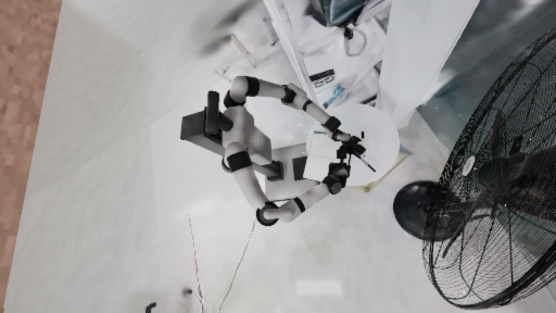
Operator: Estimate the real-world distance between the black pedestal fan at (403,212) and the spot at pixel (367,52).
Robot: A string stretched from the black pedestal fan at (403,212) to the spot at pixel (367,52) would measure 118 centimetres.
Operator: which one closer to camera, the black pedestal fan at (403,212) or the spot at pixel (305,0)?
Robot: Out of the black pedestal fan at (403,212) and the spot at pixel (305,0), closest to the camera is the spot at pixel (305,0).
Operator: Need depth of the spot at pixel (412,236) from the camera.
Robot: The distance between the camera and the spot at pixel (412,236) comes out to 145 centimetres.
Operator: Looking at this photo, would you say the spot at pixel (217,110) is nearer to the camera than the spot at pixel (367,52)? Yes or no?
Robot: Yes.
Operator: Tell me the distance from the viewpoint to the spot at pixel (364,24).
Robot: The range from the camera to the spot at pixel (364,24) is 138 centimetres.
